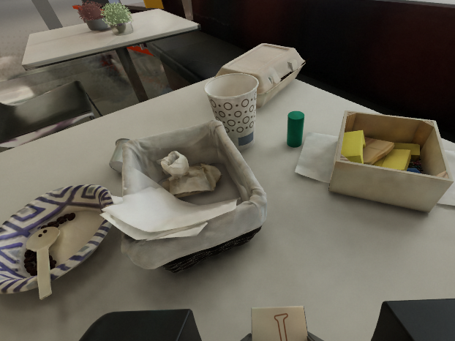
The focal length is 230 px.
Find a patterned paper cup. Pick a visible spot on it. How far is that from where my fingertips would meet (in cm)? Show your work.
Where the fingertips would meet: at (277, 338), depth ≈ 13.6 cm
Patterned paper cup: at (240, 104), depth ≈ 35.3 cm
Forward = object depth - fingertip depth = 35.3 - 13.6 = 21.7 cm
Right of the fingertips ≈ -3.5 cm
Down from the fingertips ≈ -20.3 cm
Total distance = sqrt(forward^2 + right^2 + down^2) = sqrt(21.7^2 + (-3.5)^2 + (-20.3)^2) = 29.9 cm
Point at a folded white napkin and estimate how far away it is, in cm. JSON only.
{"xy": [150, 219], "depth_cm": 21.8}
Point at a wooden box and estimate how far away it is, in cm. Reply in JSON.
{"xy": [355, 184], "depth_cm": 31.7}
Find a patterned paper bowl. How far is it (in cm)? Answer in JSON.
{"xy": [1, 276], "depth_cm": 25.3}
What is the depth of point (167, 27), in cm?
115.3
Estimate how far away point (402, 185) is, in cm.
29.2
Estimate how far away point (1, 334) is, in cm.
24.2
